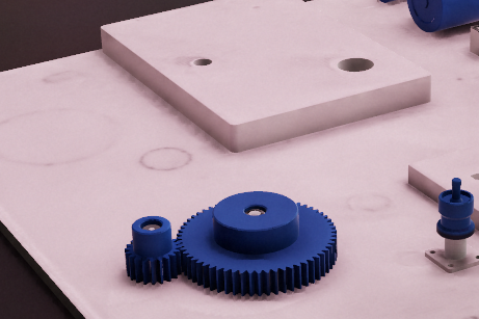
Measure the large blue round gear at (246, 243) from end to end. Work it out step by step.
Real size ~ 6.0 cm
Opposite edges: (179, 248), (336, 238)
Apparent size = sqrt((336 - 179)**2 + (248 - 238)**2) = 157 px
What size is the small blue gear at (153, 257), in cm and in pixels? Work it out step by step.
Real size ~ 2.7 cm
Opposite edges: (153, 216), (153, 284)
Apparent size = 284 - 216 = 68 px
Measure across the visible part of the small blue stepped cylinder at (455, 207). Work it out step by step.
Real size ~ 2.4 cm
Opposite edges: (455, 177), (455, 239)
Apparent size = 239 - 177 = 62 px
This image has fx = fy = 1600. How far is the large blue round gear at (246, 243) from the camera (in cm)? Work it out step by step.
Depth = focal length * real size / apparent size = 1600 * 6.0 / 157 = 61.1 cm
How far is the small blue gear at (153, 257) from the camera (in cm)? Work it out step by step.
Depth = focal length * real size / apparent size = 1600 * 2.7 / 68 = 63.5 cm
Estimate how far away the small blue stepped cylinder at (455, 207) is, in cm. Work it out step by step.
Depth = focal length * real size / apparent size = 1600 * 2.4 / 62 = 61.9 cm
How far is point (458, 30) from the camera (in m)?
0.826
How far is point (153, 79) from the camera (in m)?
0.778
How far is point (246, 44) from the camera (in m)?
0.792
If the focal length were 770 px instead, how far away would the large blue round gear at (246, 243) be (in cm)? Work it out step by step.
Depth = focal length * real size / apparent size = 770 * 6.0 / 157 = 29.4 cm
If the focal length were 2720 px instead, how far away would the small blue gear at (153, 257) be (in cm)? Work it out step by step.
Depth = focal length * real size / apparent size = 2720 * 2.7 / 68 = 108.0 cm
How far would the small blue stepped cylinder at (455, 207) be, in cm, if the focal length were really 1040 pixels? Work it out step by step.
Depth = focal length * real size / apparent size = 1040 * 2.4 / 62 = 40.3 cm
